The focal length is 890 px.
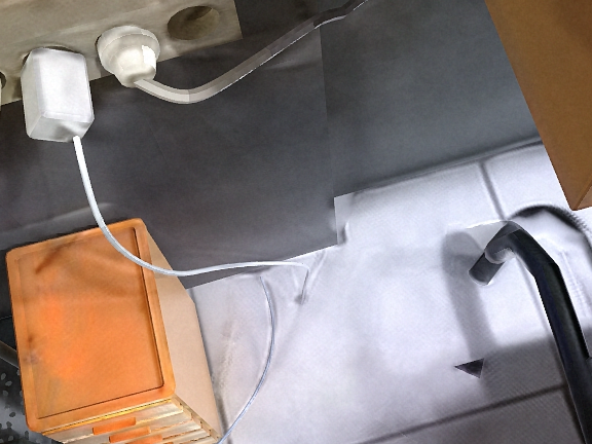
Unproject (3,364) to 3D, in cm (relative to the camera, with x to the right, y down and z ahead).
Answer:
(-34.7, 16.9, 105.4)

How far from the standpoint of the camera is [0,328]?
1020mm

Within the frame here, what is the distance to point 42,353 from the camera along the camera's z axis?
0.80 meters

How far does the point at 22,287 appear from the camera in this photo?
81.9 centimetres

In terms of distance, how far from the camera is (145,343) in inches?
31.13

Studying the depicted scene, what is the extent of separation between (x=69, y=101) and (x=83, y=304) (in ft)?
1.12

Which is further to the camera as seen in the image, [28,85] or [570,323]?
[570,323]

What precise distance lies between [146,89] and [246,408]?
59.9 centimetres

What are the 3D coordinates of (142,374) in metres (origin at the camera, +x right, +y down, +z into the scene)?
(-0.135, 0.134, 0.781)

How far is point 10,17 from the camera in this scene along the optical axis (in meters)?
0.51

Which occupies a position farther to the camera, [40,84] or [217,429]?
[217,429]

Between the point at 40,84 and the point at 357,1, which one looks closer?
the point at 40,84

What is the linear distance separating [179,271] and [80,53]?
180mm

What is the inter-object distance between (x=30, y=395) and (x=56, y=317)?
0.07m

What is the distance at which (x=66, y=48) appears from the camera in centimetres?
54.1

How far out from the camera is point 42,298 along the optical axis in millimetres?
813

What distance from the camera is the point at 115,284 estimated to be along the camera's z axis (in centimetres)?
81.3
